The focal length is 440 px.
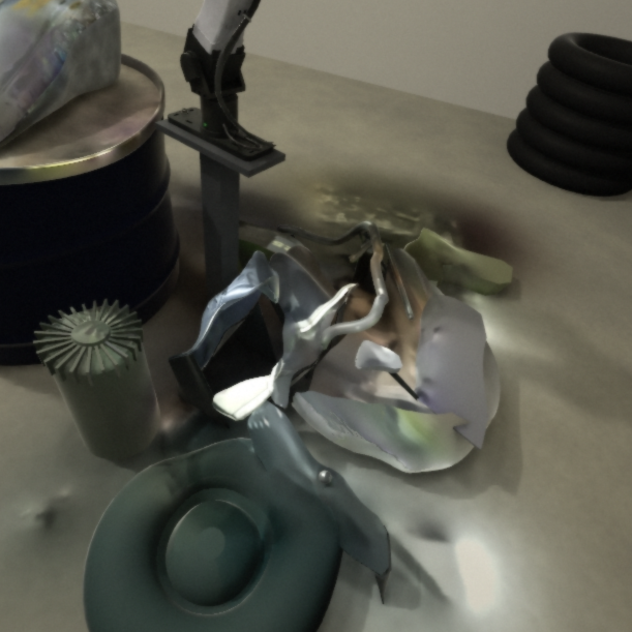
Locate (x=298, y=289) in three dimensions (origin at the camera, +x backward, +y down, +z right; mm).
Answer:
(-919, -55, -36)

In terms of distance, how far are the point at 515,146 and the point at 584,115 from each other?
0.292m

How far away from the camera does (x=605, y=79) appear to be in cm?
151.9

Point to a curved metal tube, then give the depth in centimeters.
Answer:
[365, 263], 114.0 centimeters

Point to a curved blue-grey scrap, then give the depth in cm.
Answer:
[249,282], 81.2 cm

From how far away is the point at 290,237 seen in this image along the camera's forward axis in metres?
1.184

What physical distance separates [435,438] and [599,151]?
1.498m

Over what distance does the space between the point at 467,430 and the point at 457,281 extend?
579 millimetres

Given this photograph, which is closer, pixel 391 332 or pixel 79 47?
pixel 79 47

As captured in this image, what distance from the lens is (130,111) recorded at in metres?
0.845

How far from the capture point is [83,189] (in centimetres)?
71.9

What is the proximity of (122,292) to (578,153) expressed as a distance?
66.31 inches

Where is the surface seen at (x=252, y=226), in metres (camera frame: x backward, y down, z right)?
(-1.165, -0.235, -0.166)

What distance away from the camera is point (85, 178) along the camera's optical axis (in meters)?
0.709

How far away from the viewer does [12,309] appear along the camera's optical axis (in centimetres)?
78.7

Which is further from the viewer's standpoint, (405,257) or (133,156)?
(405,257)

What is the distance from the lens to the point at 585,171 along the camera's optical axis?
1.724 m

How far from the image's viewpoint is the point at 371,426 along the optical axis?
749mm

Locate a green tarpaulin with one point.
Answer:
(452,264)
